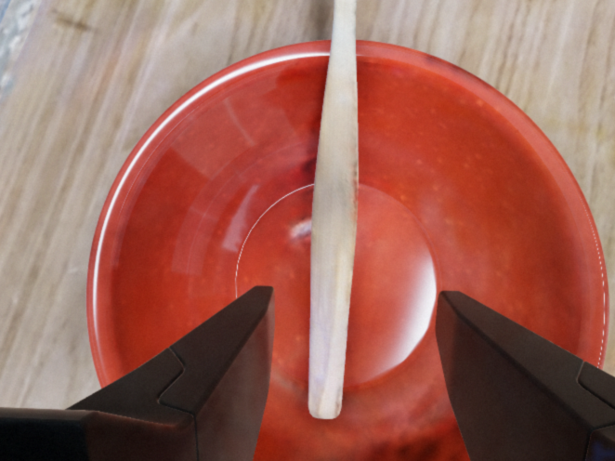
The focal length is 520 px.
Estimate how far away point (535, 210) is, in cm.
17.3
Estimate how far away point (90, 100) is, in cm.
24.5
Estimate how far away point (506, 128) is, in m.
0.17
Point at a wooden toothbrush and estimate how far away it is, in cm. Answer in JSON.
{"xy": [332, 316], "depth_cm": 18.6}
